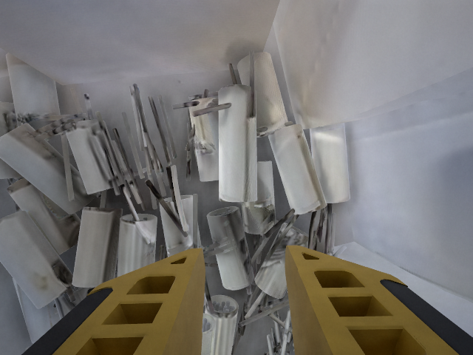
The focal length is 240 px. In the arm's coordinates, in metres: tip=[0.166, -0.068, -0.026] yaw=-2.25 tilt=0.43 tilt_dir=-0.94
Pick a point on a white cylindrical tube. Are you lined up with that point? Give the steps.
White cylindrical tube: pixel (240, 96)
Where the gripper would land: (234, 223)
Error right in the picture ≈ 0.004 m
Error up in the picture ≈ 0.067 m
Picture right, in the arm's axes = (cos(yaw), sin(yaw)) = (cos(-2.25), sin(-2.25)) = (-0.628, -0.778)
Picture up, in the arm's axes = (-sin(yaw), cos(yaw)) = (0.778, -0.628)
Move = error right × picture right + error up × picture up = 0.004 × (-0.628, -0.778) + 0.067 × (0.778, -0.628) = (0.050, -0.045) m
New position = tip + move = (0.166, -0.068) + (0.050, -0.045) = (0.216, -0.113) m
Length of the move = √(0.050² + (-0.045)²) = 0.067 m
Lined up (within 0.02 m)? 0.067 ≥ 0.02, so no
